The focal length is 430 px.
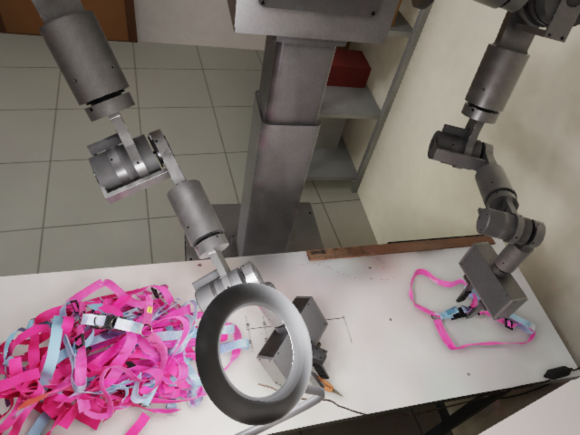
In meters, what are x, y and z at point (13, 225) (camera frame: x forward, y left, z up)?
(1.950, 1.267, -0.035)

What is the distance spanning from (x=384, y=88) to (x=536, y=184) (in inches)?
42.39

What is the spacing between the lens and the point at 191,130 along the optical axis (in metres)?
2.612

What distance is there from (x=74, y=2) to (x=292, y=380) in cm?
71.9

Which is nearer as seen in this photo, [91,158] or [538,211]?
[91,158]

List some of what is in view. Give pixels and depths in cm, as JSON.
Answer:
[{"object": "wooden ruler", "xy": [463, 243], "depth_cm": 130.6}, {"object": "black inline cord switch", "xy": [553, 372], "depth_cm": 104.5}]

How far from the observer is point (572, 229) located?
1130mm

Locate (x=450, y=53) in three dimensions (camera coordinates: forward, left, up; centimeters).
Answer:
(161.2, -60.8, 62.2)

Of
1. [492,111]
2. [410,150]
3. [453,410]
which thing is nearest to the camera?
[492,111]

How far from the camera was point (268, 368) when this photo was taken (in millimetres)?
812

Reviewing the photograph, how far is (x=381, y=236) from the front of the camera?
2.207 m

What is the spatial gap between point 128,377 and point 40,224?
146.6 centimetres

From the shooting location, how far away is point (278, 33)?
85.0 cm

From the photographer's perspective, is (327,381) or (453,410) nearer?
(327,381)

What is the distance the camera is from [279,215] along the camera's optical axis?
1.287m

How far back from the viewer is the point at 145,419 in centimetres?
81.8

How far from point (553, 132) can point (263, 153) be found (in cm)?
80.5

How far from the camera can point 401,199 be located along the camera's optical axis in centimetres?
199.8
